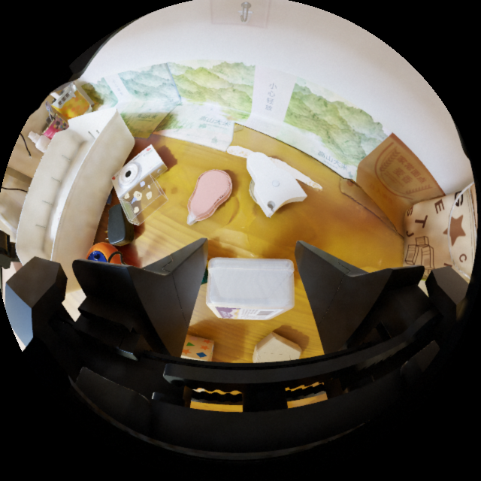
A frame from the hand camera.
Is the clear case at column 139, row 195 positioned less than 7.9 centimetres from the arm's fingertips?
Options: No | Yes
No
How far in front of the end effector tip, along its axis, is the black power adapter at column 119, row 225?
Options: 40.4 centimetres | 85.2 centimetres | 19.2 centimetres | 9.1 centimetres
9.1 centimetres
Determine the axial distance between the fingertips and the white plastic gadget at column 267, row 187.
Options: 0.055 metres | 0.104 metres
0.104 metres
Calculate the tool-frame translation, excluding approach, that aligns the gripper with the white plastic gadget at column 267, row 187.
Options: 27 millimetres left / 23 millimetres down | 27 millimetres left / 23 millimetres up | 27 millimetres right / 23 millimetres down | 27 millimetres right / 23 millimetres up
27 millimetres right / 23 millimetres up
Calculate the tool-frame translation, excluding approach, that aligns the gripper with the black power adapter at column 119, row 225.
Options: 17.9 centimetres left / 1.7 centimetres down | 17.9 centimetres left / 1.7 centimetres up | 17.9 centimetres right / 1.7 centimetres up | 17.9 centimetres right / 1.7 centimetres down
17.9 centimetres left / 1.7 centimetres down
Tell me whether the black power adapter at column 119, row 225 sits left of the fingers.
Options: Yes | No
Yes
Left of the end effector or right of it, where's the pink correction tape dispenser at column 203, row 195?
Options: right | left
left
